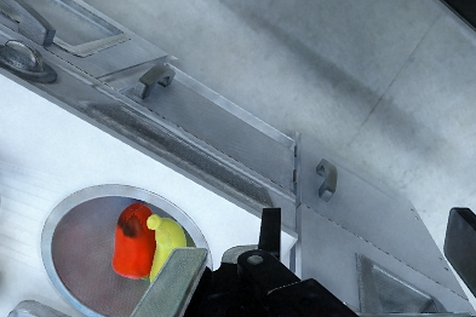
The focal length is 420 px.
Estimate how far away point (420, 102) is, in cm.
77.4
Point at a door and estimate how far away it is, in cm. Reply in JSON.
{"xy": [224, 130], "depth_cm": 54.6}
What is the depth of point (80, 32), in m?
0.561
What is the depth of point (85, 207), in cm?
40.5
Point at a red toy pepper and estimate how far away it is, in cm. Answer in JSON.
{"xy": [133, 247], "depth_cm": 41.9}
